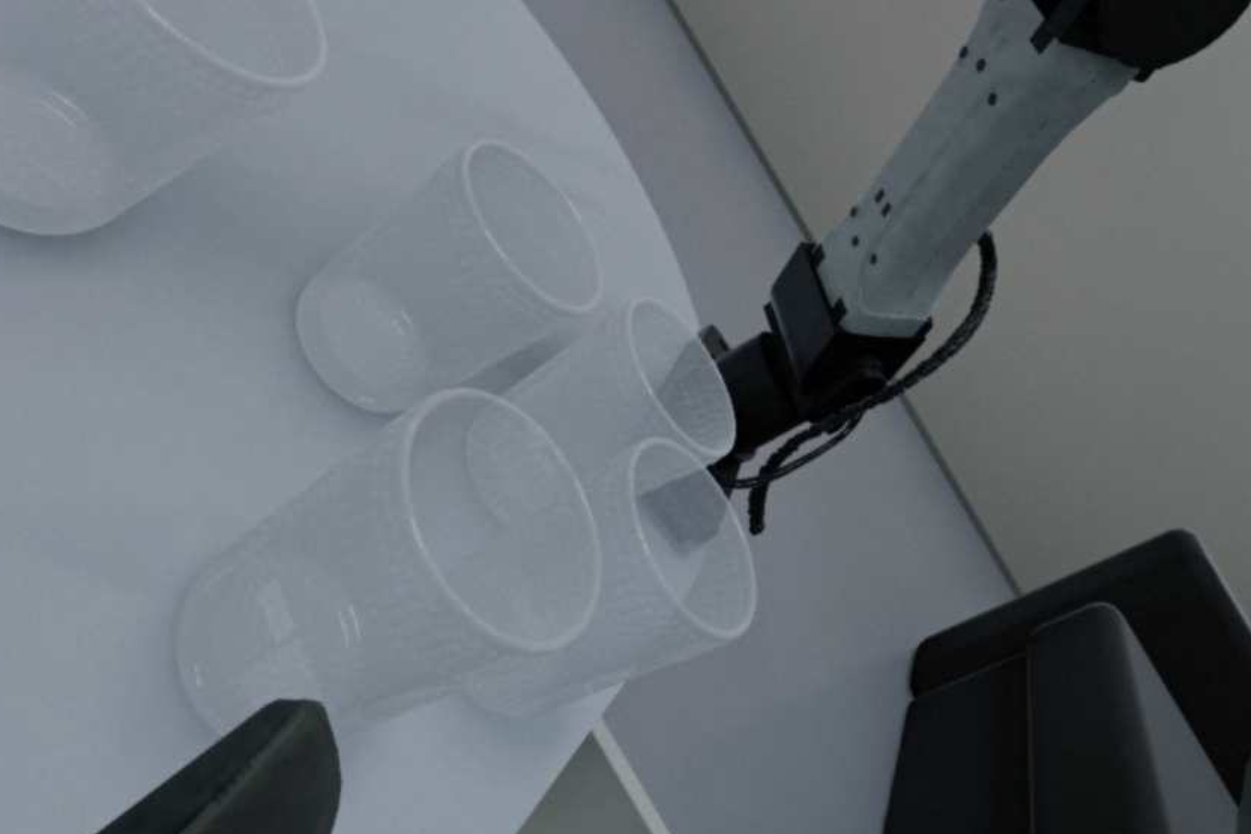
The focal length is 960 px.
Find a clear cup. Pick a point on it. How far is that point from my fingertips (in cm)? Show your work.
Where the fingertips would meet: pixel (781, 759), depth ≈ 9.4 cm
Clear cup: pixel (439, 589), depth ≈ 23.1 cm
Forward = object depth - fingertip depth = 23.1 - 9.4 = 13.7 cm
Right of the fingertips ≈ -7.8 cm
Down from the fingertips ≈ 2.6 cm
Straight-line distance = √(forward² + right² + down²) = √(13.7² + (-7.8)² + 2.6²) = 16.0 cm
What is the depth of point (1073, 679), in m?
1.395
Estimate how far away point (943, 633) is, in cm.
184.6
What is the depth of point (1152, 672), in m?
1.532
